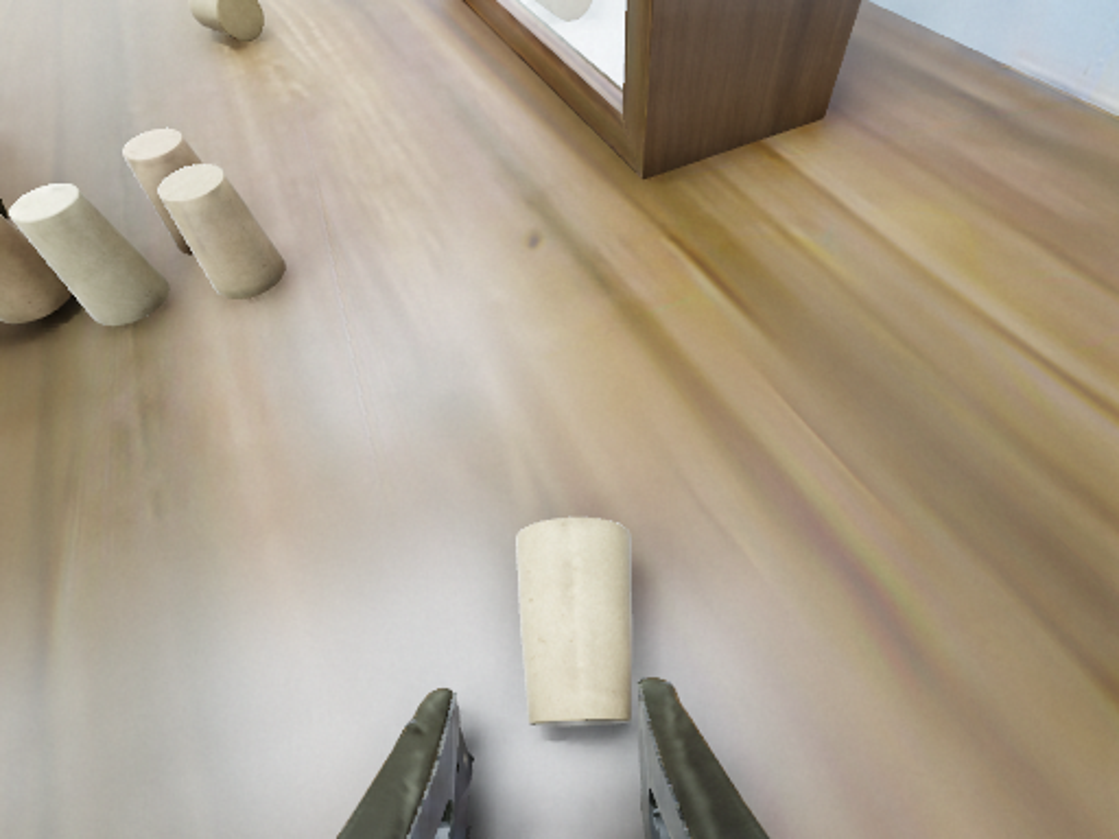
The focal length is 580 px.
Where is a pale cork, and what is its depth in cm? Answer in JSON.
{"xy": [108, 254], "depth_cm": 14.9}
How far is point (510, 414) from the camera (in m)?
0.14
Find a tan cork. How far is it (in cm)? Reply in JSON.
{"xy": [560, 676], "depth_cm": 8.7}
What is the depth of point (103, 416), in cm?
14.3
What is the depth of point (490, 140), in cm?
20.6
